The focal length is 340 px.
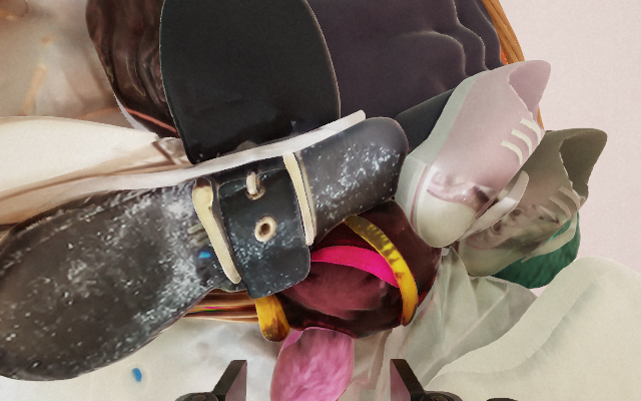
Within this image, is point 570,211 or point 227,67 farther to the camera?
point 570,211

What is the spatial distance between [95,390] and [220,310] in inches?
3.24

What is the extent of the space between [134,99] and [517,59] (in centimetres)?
43.7

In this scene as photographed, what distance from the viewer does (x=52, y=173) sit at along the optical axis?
105 mm

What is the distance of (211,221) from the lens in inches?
5.42

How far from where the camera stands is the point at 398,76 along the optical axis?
0.313m

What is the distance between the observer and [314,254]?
0.570ft

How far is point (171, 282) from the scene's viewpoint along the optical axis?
5.84 inches

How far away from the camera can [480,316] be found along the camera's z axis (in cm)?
22.2

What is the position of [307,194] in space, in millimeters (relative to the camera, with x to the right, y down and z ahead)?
(-6, -3, 170)

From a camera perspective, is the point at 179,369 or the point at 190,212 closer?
the point at 190,212

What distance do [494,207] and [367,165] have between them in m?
0.079

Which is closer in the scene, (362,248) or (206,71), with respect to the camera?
(206,71)

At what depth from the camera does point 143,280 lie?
142 millimetres

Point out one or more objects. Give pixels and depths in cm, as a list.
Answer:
- pink rounded block (318,369): 16.1 cm
- black sandal (81,285): 13.0 cm
- dark maroon cap (362,255): 17.8 cm
- pale pink sneaker (436,190): 19.6 cm

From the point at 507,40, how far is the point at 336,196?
381mm

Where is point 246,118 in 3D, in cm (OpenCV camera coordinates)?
(-3.5, -3.8, 15.8)

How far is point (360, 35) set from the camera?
0.292 meters
